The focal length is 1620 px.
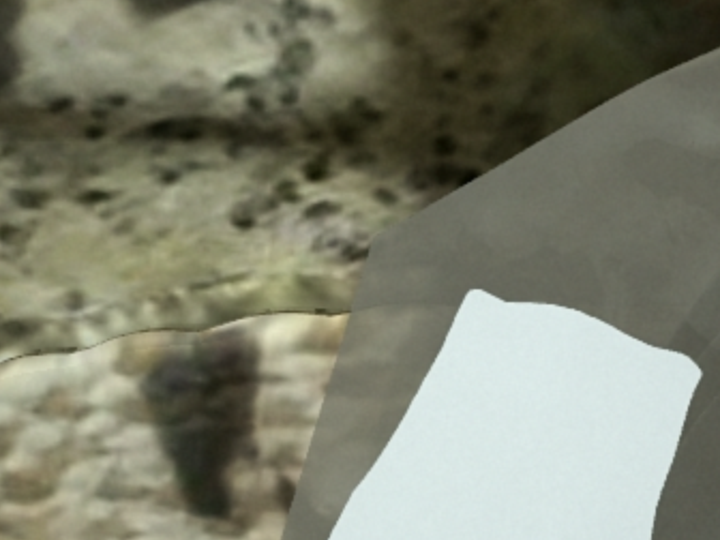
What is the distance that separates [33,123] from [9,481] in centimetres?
5.5

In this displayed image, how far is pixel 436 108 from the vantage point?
0.573 ft

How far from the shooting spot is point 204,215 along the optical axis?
186 mm

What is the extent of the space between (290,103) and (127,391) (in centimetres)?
4.5

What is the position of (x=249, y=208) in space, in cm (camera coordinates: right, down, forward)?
(-1.2, -0.7, 18.5)

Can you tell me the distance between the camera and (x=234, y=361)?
0.194m

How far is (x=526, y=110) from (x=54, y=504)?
84 millimetres

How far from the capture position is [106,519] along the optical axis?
216mm

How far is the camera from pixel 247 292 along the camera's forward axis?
194 millimetres

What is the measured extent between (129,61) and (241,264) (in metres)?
0.030

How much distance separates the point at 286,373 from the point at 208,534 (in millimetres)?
33

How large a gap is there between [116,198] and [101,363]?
2.3cm

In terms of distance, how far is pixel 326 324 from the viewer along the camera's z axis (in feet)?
0.630

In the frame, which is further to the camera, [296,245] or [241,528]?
[241,528]

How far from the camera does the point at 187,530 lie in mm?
217

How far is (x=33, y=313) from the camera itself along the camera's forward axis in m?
0.198

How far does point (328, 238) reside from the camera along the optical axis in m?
0.188

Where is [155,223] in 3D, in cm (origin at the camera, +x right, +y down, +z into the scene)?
(-2.3, -0.5, 18.7)

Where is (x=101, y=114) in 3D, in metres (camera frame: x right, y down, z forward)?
(-0.027, -0.017, 0.177)
